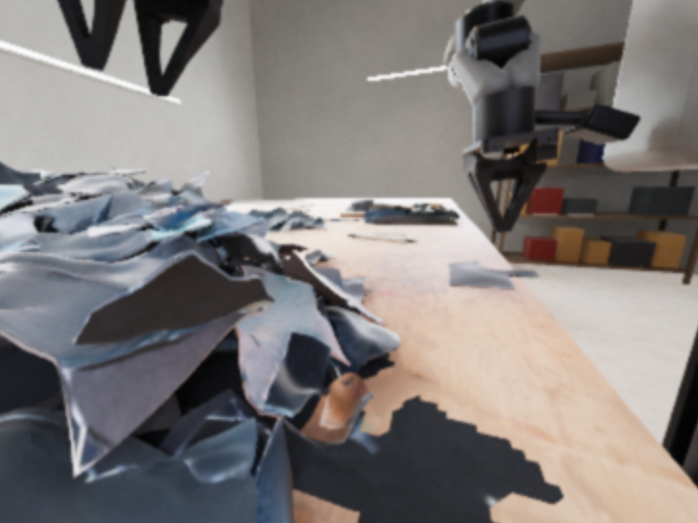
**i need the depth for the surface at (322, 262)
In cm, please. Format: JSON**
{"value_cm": 40.4}

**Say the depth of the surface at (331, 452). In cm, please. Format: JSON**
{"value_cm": 11.1}

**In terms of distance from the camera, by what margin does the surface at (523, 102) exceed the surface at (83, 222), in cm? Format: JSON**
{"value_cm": 7.7}

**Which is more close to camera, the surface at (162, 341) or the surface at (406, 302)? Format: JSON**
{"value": "surface at (162, 341)"}

